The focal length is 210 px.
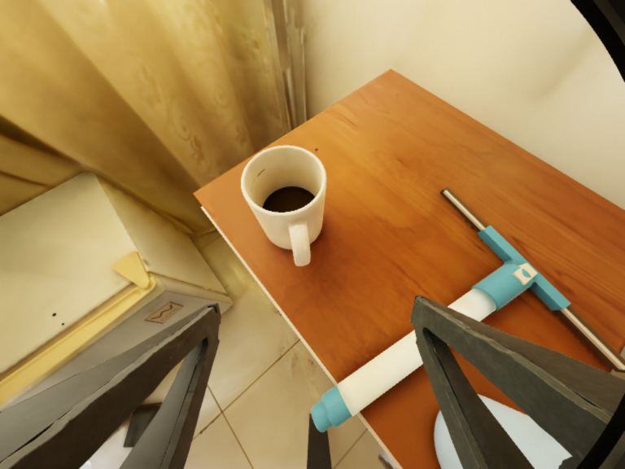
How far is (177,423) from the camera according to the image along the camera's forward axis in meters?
0.069

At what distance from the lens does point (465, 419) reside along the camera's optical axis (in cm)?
6.8

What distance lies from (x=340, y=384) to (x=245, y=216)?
0.229 meters

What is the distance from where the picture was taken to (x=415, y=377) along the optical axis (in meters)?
0.221

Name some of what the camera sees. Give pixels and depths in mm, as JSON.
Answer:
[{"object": "white coffee mug", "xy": [281, 178], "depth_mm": 255}]

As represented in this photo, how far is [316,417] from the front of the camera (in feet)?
0.624

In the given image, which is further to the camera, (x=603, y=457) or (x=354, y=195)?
(x=354, y=195)

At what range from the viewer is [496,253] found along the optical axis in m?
0.268

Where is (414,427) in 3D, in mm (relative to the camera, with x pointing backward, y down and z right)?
(-205, 189, 100)

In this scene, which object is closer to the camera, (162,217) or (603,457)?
(603,457)

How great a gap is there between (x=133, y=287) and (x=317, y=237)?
454 mm

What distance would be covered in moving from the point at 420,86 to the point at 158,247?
2.451 feet

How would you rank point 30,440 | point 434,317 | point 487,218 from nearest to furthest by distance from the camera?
point 30,440, point 434,317, point 487,218

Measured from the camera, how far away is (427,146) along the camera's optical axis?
13.40 inches

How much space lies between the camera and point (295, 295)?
0.831ft

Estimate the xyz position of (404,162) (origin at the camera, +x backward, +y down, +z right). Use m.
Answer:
(-0.329, -0.113, 0.145)

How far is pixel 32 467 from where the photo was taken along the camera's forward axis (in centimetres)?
3.3

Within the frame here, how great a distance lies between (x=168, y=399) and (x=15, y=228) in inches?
31.82
